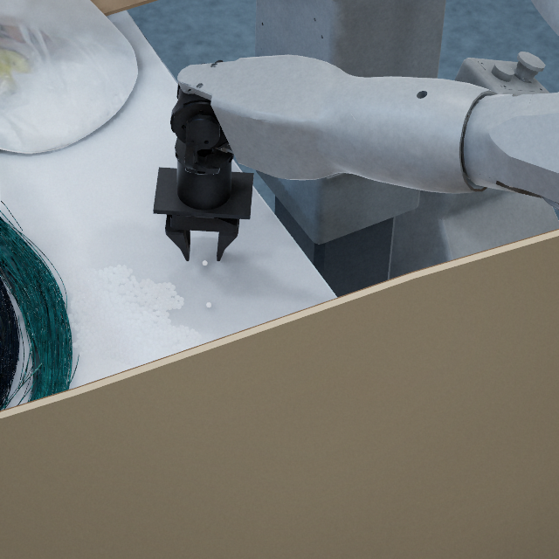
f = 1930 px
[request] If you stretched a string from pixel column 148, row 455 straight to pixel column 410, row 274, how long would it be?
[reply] I get 0.21 m.
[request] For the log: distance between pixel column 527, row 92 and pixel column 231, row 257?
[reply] It's about 0.58 m.
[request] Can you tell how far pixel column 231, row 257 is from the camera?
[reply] I'd estimate 2.14 m.
